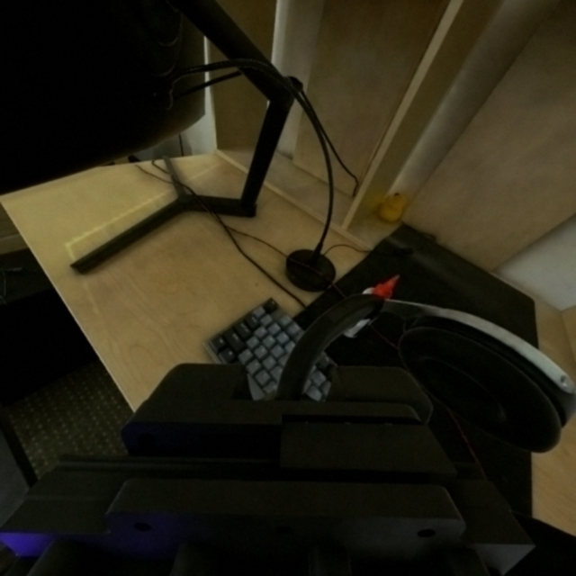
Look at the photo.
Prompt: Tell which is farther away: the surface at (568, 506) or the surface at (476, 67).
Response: the surface at (476, 67)

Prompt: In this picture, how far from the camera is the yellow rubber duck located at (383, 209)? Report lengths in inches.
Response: 25.2 inches

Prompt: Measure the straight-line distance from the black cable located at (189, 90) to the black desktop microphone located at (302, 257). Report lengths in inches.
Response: 15.4 inches

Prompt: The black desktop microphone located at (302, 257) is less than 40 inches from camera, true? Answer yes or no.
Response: yes

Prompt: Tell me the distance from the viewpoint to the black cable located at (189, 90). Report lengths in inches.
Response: 14.7 inches

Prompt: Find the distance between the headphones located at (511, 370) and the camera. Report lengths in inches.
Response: 4.7 inches

